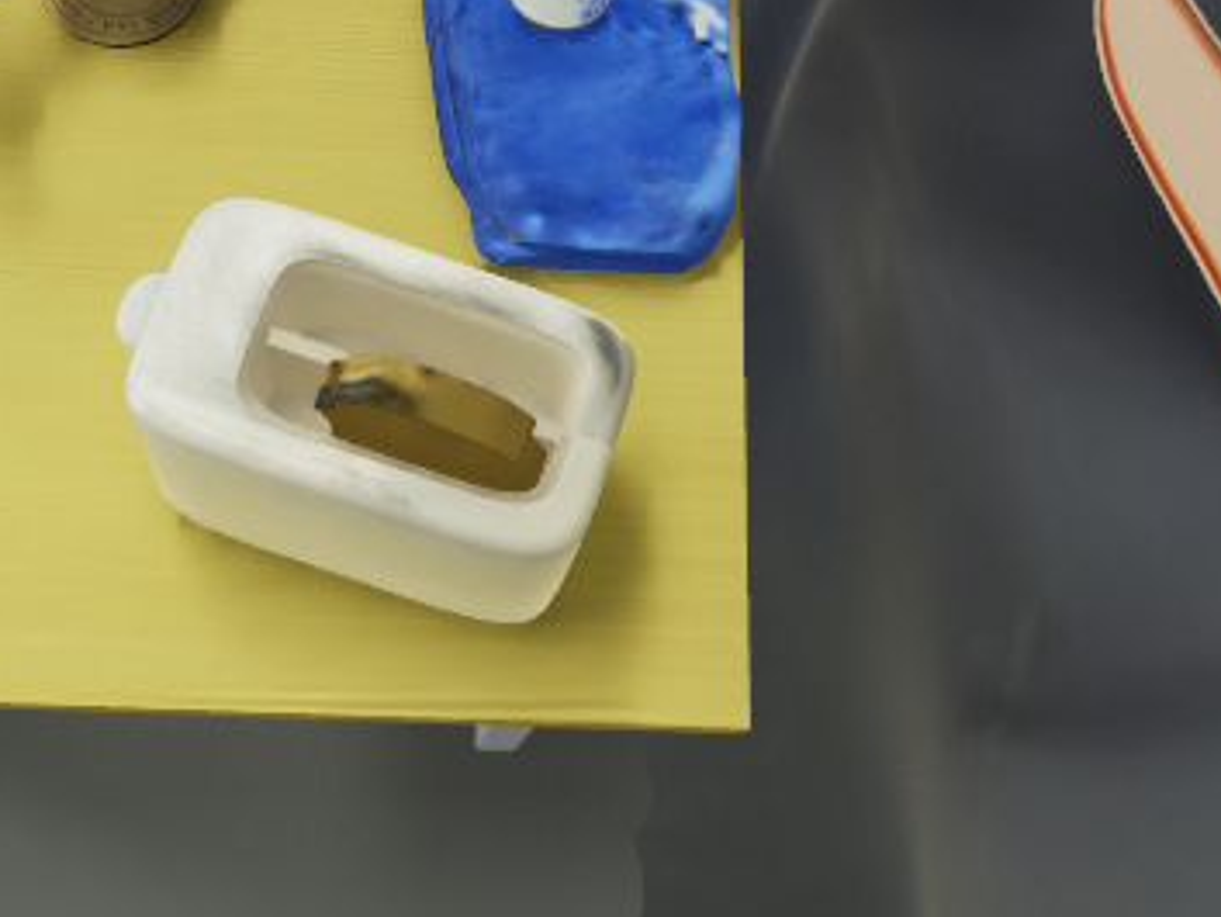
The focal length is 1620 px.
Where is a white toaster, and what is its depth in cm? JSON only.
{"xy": [240, 406], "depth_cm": 71.7}
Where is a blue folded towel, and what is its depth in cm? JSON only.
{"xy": [575, 147], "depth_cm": 90.6}
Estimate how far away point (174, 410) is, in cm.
71.4
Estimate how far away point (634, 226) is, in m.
0.897
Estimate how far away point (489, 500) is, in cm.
71.7
